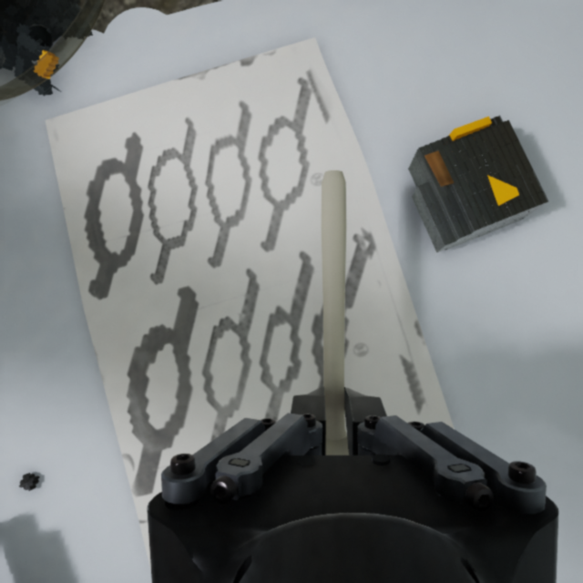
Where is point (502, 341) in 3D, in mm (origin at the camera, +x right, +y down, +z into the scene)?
(123, 29, 294)

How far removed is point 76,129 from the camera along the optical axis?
322 mm

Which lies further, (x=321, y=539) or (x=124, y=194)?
(x=124, y=194)

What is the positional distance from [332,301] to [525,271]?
13.9 centimetres

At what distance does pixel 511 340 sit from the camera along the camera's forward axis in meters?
0.294

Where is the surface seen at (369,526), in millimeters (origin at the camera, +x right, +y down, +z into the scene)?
(13, 39, 85)

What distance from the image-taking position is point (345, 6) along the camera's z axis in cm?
32.7

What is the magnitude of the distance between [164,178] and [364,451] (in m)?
0.221

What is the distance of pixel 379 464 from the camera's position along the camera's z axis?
0.436ft

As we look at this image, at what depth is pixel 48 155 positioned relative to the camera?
32.6 cm

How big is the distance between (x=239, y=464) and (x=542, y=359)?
0.763 feet

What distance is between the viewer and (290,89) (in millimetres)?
311

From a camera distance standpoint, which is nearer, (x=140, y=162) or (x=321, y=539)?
(x=321, y=539)

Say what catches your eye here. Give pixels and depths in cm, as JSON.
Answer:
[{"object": "small black brick cube", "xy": [445, 154], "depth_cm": 27.2}]

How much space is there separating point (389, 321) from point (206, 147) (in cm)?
15.5

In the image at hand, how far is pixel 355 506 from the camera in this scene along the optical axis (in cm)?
11.4

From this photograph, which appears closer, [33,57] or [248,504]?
[248,504]

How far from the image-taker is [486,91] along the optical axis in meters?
0.314
